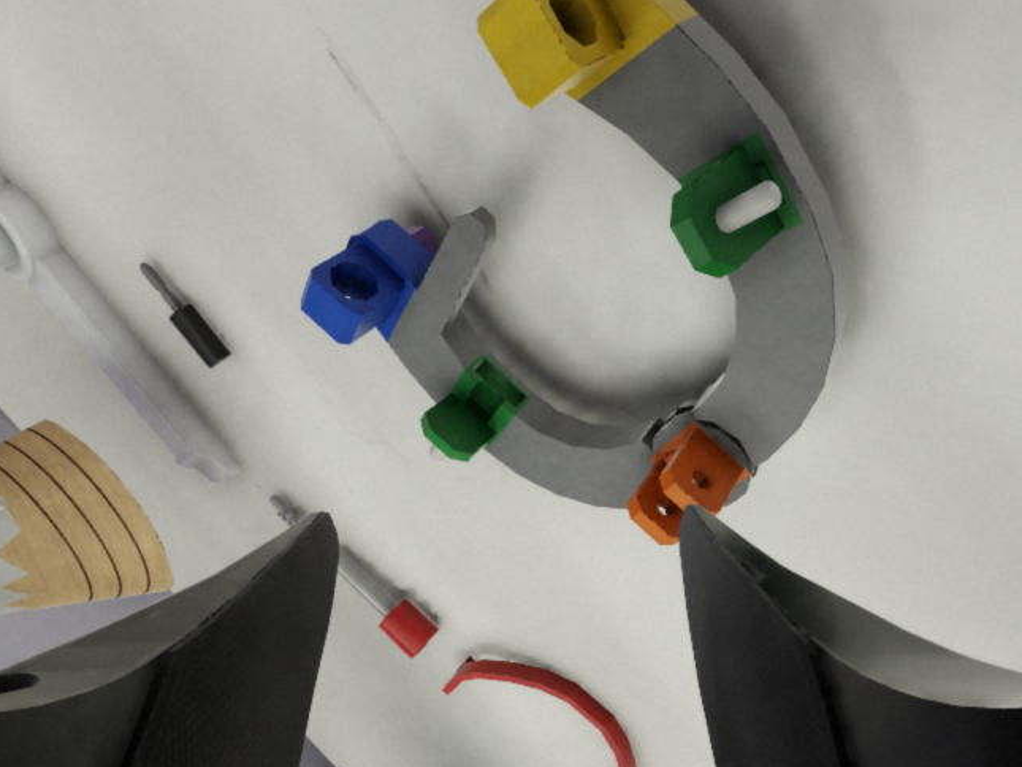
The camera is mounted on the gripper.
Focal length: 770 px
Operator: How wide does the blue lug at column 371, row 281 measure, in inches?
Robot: 1.2 in
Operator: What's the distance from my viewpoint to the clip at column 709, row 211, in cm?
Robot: 19.1 cm
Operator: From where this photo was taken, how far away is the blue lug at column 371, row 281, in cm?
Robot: 28.2 cm
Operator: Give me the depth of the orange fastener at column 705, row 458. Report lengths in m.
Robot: 0.250 m
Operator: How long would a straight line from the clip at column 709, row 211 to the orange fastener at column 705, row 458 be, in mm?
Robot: 85 mm
